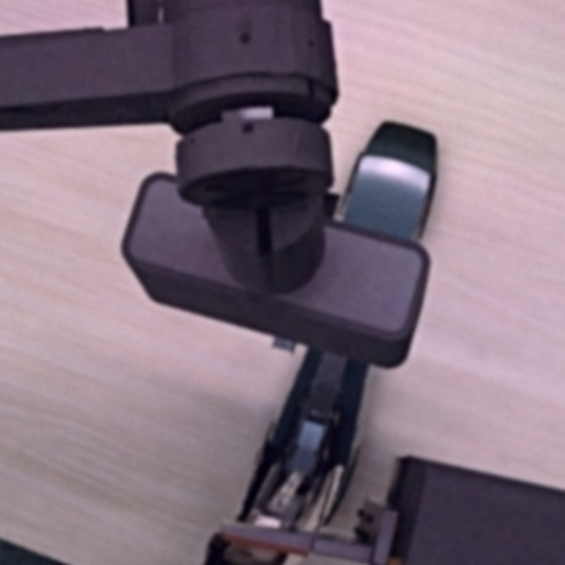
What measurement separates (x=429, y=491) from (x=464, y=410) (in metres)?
0.23

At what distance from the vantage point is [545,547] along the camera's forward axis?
0.70 metres

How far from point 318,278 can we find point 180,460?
247 mm

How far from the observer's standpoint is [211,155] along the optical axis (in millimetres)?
552

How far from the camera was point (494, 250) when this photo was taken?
0.94 meters

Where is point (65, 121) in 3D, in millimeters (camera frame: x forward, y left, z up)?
(595, 81, 60)

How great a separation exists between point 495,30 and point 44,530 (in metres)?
0.40

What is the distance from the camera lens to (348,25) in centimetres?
97.4

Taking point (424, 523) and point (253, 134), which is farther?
point (424, 523)

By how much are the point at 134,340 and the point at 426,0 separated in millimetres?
274

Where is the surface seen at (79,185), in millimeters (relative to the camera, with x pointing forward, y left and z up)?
(961, 122, 58)

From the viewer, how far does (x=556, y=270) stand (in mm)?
935

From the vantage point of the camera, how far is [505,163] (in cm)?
95.0

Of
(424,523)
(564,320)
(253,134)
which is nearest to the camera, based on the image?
(253,134)

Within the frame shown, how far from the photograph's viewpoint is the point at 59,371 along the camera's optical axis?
93.7 centimetres

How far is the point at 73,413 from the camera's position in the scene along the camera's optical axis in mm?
931

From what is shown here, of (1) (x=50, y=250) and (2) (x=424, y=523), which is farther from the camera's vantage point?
(1) (x=50, y=250)

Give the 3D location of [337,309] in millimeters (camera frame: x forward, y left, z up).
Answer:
(708, -25, -12)

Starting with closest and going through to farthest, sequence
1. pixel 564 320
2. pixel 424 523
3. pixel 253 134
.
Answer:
pixel 253 134 < pixel 424 523 < pixel 564 320

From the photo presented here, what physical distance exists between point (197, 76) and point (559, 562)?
29.1cm

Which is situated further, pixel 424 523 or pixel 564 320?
pixel 564 320

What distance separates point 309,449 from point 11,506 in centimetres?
18.2

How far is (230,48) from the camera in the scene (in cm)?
55.1
